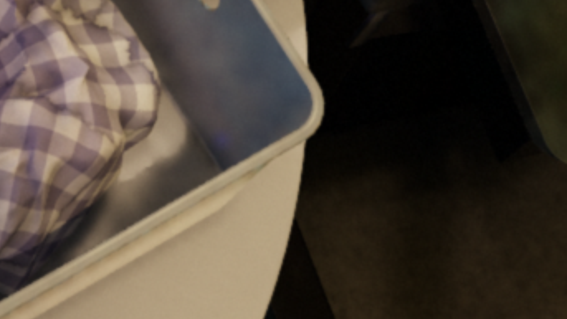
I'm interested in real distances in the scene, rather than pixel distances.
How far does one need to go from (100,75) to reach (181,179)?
0.10 metres

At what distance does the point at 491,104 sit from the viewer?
1.74 meters

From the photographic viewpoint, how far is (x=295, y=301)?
1.65 metres

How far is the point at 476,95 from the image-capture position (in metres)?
1.77

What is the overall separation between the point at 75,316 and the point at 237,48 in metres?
0.19

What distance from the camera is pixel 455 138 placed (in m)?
1.88

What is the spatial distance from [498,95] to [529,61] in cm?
76.4

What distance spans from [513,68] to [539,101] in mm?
28

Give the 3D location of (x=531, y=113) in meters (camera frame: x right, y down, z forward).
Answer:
(0.162, -0.030, 0.949)

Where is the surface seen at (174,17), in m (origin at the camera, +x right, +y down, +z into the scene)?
(-0.068, -0.089, 0.912)

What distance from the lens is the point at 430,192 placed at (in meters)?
1.84

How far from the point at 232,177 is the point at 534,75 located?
0.27 m

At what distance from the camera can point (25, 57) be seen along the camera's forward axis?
86.0cm

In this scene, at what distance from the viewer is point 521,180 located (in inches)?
74.14

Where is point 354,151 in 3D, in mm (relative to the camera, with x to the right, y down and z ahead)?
(89, -10, 1832)

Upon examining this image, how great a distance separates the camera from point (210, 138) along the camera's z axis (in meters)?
0.95

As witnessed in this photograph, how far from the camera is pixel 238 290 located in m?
0.94
